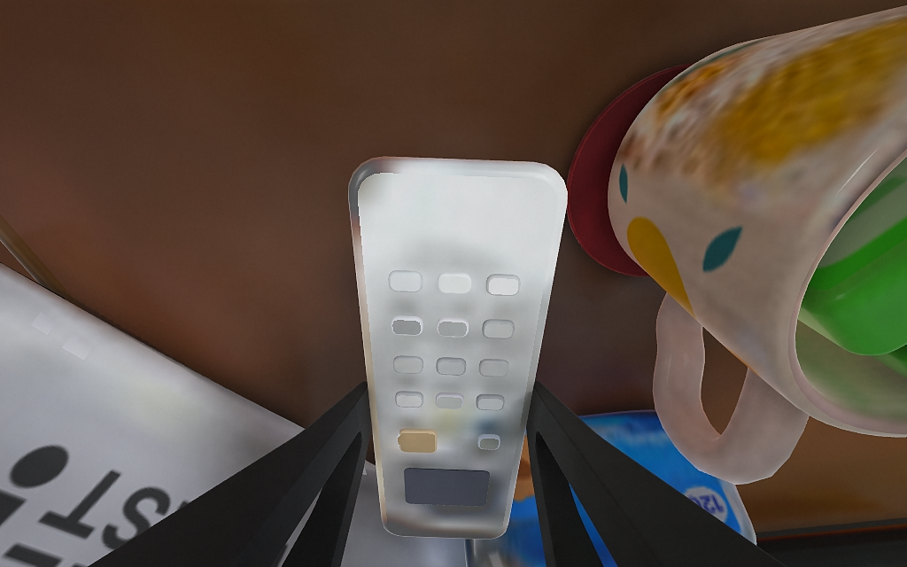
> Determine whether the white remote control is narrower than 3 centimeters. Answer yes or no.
No
